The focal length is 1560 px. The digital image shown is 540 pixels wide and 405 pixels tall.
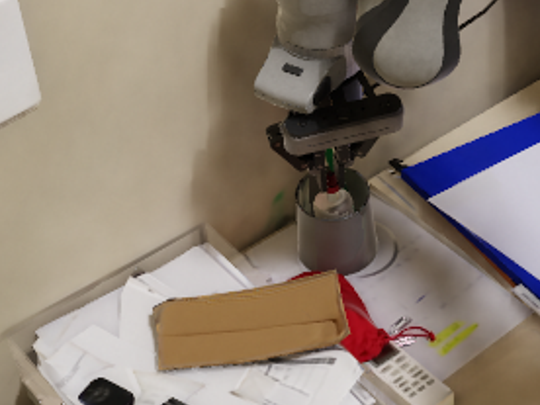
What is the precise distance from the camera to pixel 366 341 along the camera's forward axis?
164.8cm

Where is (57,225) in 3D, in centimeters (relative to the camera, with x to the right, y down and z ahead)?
(-21.9, 2.4, 163.0)

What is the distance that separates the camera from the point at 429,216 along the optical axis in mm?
1828

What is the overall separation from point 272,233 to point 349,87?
307mm

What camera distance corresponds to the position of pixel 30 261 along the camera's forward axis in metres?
1.633

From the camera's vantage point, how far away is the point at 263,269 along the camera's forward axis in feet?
5.867

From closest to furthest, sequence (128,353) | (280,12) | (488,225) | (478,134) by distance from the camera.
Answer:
(280,12)
(128,353)
(488,225)
(478,134)

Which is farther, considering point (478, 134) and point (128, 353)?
point (478, 134)

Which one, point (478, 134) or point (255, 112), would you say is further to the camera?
point (478, 134)

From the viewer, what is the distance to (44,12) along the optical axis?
1.472 m

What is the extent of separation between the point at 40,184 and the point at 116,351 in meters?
0.201

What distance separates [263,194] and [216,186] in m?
0.076

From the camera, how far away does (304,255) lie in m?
1.774

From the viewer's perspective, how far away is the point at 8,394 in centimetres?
172.0

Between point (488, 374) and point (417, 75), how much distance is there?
386 mm

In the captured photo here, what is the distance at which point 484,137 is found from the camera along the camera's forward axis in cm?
188.0

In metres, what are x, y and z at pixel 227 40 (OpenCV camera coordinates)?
(-0.044, -0.170, 1.634)
